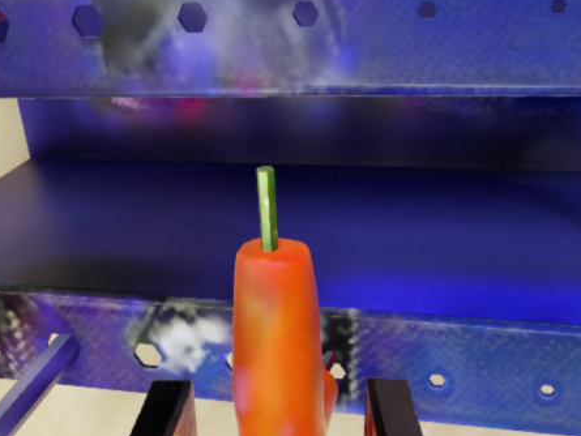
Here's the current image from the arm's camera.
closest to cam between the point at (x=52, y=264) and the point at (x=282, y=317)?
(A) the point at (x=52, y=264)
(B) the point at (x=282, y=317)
B
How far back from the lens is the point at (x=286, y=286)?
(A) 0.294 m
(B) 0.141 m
B
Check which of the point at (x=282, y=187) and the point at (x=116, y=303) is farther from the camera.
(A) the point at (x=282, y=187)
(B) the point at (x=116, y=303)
A
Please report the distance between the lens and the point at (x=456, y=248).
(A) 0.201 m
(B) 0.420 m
A
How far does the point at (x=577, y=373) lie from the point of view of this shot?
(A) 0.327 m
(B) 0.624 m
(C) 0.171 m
C
